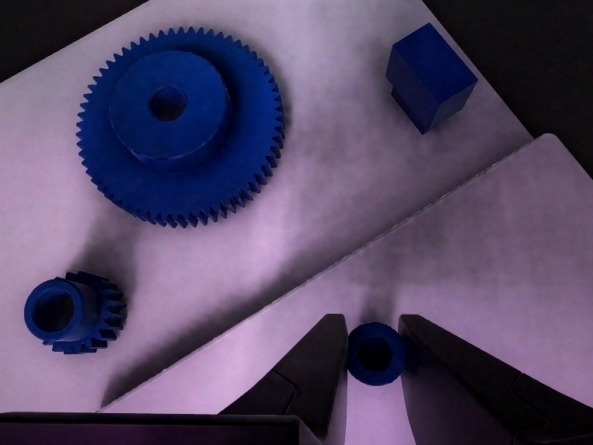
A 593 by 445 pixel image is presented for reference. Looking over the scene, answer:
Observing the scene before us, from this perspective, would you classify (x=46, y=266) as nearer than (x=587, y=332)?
No

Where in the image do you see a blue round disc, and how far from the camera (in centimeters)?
(160, 122), 13.7 centimeters

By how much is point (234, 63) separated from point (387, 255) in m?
0.07

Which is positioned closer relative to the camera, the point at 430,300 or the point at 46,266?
the point at 430,300

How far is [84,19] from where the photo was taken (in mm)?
177

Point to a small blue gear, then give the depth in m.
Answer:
[83,319], 0.126 m

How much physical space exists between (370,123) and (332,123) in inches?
0.46

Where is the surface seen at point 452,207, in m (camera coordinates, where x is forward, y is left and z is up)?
(0.133, -0.042, 0.004)

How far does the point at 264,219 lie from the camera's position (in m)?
0.15

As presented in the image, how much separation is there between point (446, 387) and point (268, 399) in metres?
0.03

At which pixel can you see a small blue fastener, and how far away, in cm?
(369, 353), 10.5 cm

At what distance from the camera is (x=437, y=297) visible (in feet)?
0.42

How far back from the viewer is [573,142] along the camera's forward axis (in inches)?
6.14

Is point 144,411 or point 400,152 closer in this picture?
point 144,411

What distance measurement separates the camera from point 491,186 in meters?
0.13

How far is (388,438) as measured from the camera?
0.395 feet

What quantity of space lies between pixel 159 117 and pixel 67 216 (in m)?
0.04

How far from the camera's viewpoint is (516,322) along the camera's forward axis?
0.410 feet

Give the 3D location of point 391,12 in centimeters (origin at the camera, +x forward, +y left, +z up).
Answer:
(16.4, -3.1, 6.9)

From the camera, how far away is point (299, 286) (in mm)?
130
